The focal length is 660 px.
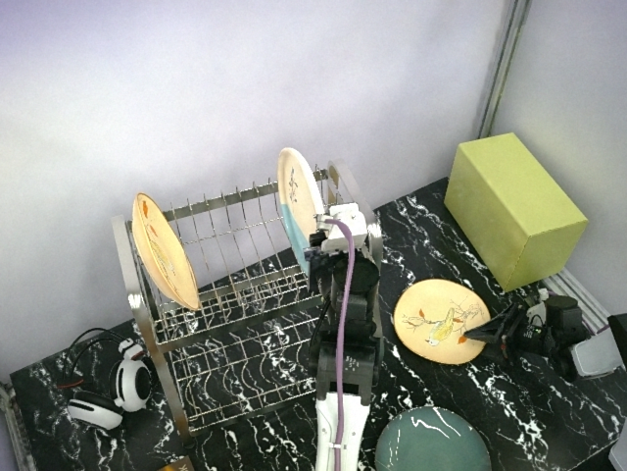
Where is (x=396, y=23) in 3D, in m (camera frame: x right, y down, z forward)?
(0.153, -0.392, 1.211)

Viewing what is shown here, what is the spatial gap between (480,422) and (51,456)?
32.39 inches

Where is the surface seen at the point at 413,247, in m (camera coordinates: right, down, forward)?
(0.234, 0.028, 1.525)

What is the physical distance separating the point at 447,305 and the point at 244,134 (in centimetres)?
57.6

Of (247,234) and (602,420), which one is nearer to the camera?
(602,420)

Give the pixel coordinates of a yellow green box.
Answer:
[541, 220]

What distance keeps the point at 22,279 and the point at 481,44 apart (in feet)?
3.372

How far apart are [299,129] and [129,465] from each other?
714 mm

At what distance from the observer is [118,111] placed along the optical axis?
102.6 cm

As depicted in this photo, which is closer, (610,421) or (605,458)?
(605,458)

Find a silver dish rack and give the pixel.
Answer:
[131,261]

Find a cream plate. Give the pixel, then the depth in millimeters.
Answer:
(153, 243), 1012 millimeters

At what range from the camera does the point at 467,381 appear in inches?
52.26

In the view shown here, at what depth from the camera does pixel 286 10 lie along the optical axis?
3.469 feet

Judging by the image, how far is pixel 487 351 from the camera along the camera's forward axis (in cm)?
134.2

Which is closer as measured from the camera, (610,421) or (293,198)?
(293,198)

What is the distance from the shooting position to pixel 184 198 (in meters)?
1.251

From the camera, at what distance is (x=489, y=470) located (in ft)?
3.920

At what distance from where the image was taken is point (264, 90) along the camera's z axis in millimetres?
1158

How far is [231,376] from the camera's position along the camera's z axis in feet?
4.379
